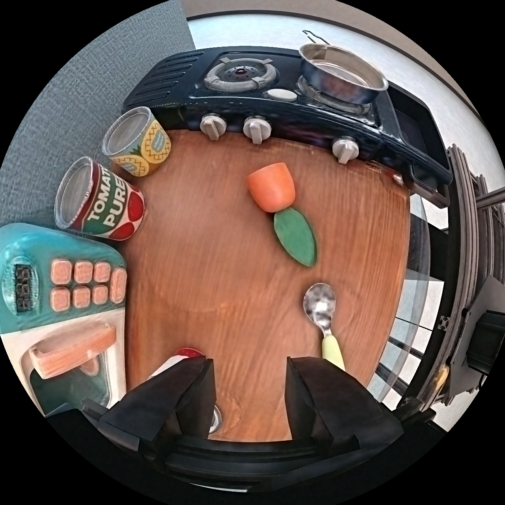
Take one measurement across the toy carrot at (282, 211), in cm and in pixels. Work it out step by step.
Actual size ≈ 8.6 cm
Edge pixels: (263, 167), (307, 266)
Size in the image = √((307 - 263)² + (266 - 167)²) = 108 px
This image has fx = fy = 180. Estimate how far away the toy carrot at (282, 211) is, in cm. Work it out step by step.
Distance = focal length · actual size / size in the image = 180 · 8.6 / 108 = 14.3 cm
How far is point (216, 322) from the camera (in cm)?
16.1
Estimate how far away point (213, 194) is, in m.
0.171
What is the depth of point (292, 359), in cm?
6.1
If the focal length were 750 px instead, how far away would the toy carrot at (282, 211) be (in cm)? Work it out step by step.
Distance = focal length · actual size / size in the image = 750 · 8.6 / 108 = 59.7 cm
